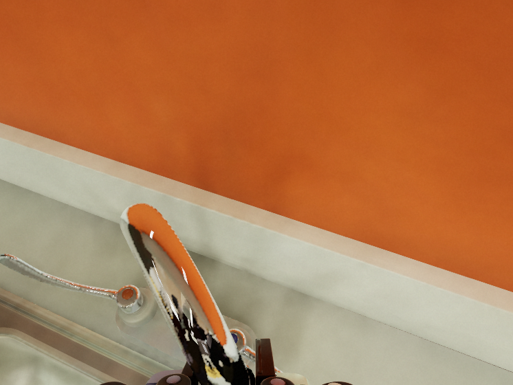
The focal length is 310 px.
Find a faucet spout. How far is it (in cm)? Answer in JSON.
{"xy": [164, 260], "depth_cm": 10.8}
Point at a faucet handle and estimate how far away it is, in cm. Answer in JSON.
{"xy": [128, 296], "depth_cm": 27.6}
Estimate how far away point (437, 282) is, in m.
0.25
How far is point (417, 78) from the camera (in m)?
0.16
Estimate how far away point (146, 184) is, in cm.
30.9
